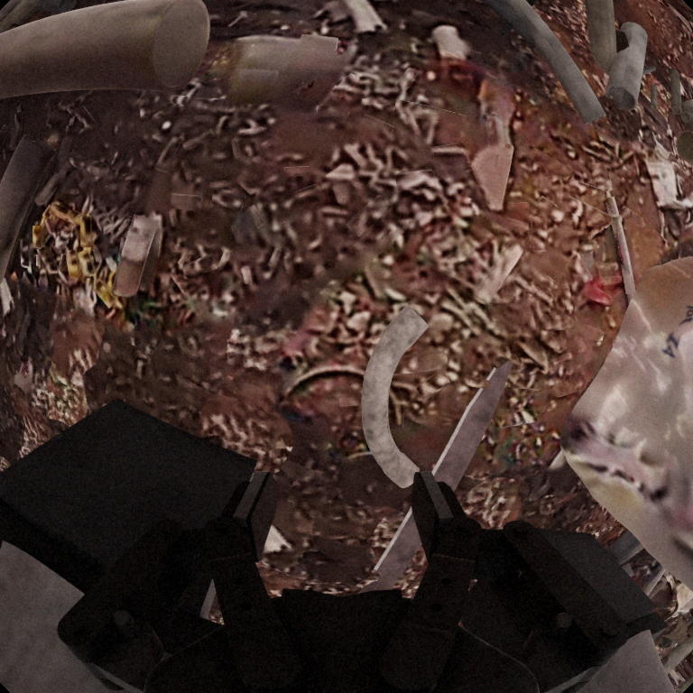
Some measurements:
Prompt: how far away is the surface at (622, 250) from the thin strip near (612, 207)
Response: They're about 42 mm apart.

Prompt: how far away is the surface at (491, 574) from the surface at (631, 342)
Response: They're about 273 mm apart.

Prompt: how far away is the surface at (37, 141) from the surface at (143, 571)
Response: They're about 384 mm apart.

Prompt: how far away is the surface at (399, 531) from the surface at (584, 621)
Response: They're about 246 mm apart.

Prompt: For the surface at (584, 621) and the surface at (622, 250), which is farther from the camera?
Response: The surface at (622, 250), it's more distant.

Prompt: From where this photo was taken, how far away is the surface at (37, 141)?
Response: Roughly 181 mm.

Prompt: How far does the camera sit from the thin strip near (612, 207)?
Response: Looks like 221 mm.

